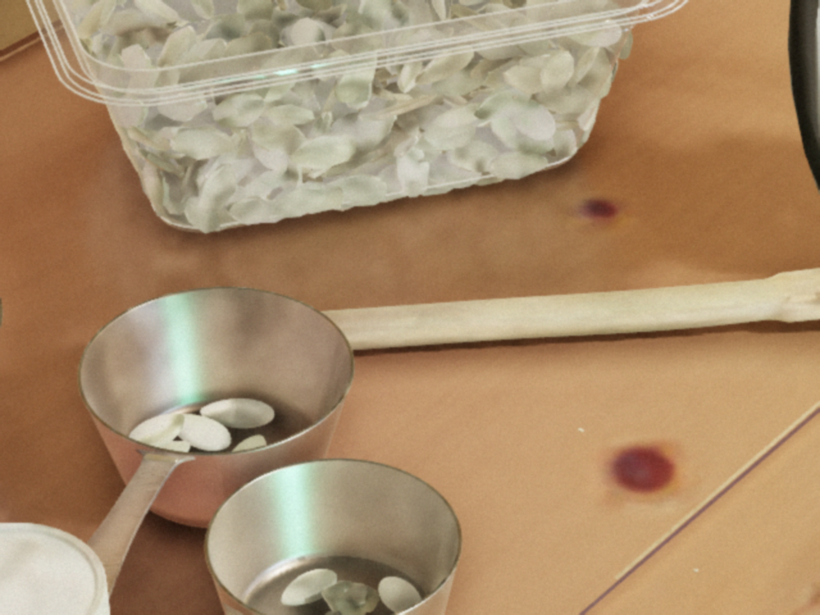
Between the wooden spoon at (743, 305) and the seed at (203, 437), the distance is 6 inches.
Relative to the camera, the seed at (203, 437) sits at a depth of 28 inches.
